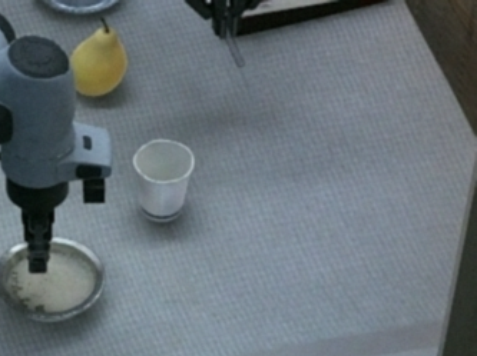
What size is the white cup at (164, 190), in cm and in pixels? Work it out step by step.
Real span ≈ 10.3 cm
Opposite edges: (164, 140), (164, 221)
Apparent span = 221 - 140 = 81 px
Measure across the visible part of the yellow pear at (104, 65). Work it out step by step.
Real span ≈ 7.0 cm
Opposite edges: (79, 45), (121, 79)
Apparent span = √((121 - 79)² + (79 - 45)²) = 54 px
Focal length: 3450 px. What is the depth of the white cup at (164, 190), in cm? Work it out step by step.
Depth = focal length × real span / apparent span = 3450 × 10.3 / 81 = 438.7 cm
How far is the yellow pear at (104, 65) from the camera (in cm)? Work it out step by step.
Depth = focal length × real span / apparent span = 3450 × 7.0 / 54 = 447.2 cm
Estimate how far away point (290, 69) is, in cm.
452.2
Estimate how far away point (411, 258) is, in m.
4.29
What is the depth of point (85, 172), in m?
4.03
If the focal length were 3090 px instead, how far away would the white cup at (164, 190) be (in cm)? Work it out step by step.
Depth = focal length × real span / apparent span = 3090 × 10.3 / 81 = 392.9 cm
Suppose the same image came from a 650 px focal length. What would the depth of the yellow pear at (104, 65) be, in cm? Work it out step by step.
Depth = focal length × real span / apparent span = 650 × 7.0 / 54 = 84.3 cm
